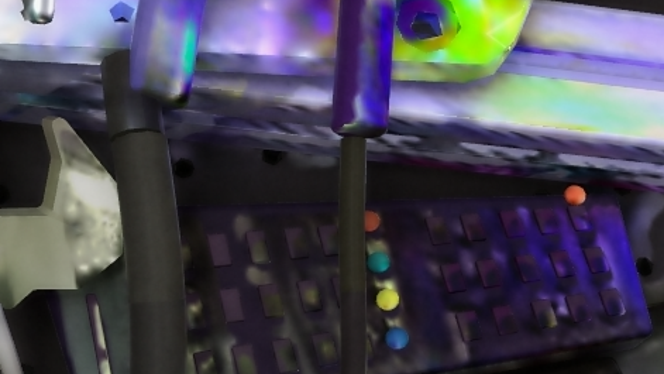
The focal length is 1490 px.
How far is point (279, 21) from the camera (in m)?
0.378
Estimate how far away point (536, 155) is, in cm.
42.6
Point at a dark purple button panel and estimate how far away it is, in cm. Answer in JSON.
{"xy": [495, 291], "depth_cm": 41.1}
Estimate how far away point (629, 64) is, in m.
0.418
